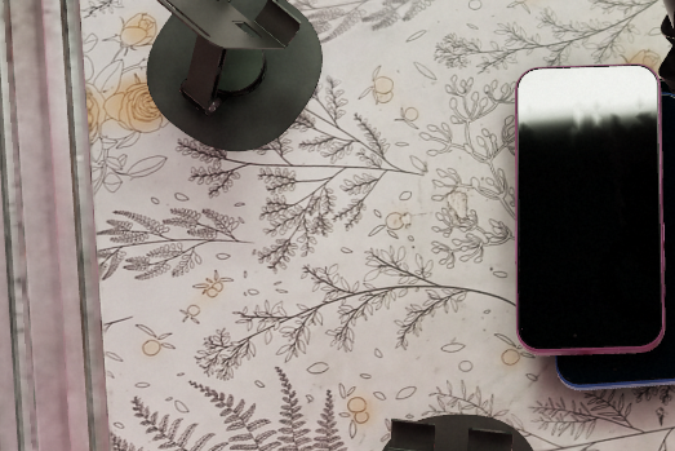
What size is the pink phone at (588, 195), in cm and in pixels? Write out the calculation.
Actual size ≈ 14.8 cm
Edge pixels: (586, 64), (591, 353)
Apparent size = √((591 - 586)² + (353 - 64)²) = 289 px
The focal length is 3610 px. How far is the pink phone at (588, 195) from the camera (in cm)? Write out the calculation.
Depth = focal length · actual size / apparent size = 3610 · 14.8 / 289 = 184.9 cm
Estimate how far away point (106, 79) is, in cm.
180.1
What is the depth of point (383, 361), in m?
1.768
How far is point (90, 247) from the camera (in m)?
1.809
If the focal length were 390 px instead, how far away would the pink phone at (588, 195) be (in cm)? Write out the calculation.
Depth = focal length · actual size / apparent size = 390 · 14.8 / 289 = 20.0 cm
